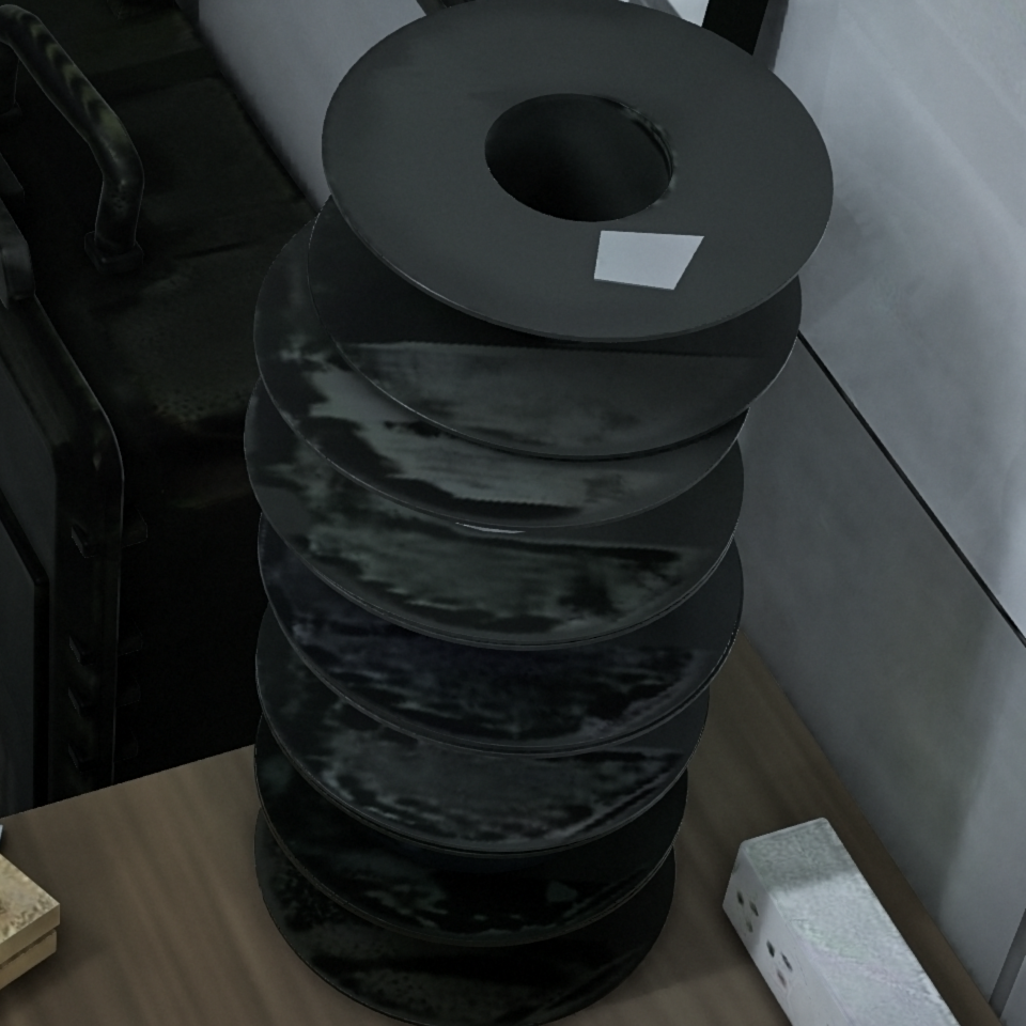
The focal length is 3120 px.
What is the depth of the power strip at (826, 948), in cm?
151.5
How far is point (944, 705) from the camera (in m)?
1.430
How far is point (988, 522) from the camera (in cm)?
135.1
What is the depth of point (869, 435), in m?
1.432
